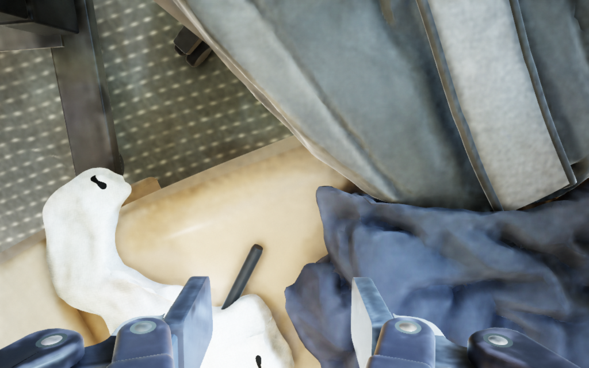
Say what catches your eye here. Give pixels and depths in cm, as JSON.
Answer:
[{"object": "black pen", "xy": [230, 299], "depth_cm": 37.3}, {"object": "white cloth", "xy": [86, 234], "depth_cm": 38.1}]

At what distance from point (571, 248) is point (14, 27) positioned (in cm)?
68.2

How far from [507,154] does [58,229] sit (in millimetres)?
386

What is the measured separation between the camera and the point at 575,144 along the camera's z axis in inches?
11.00

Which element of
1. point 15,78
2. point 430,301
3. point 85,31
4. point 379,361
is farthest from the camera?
point 15,78

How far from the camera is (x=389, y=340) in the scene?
9.0 centimetres

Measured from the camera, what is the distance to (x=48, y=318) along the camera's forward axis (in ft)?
1.209

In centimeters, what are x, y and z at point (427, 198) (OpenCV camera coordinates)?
(9.5, 1.0, 29.4)

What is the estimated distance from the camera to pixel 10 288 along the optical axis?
343 mm

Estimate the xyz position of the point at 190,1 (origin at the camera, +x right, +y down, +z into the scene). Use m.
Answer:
(-0.063, -0.111, 0.252)

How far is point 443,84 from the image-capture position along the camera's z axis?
25.5 cm

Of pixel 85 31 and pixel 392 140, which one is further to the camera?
pixel 85 31

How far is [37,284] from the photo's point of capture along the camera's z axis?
372mm

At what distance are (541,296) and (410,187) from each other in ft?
0.406

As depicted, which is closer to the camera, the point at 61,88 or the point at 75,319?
the point at 75,319

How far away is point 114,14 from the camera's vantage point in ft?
2.340

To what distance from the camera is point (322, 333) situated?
31.7 centimetres

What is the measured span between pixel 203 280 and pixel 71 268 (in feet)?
0.968
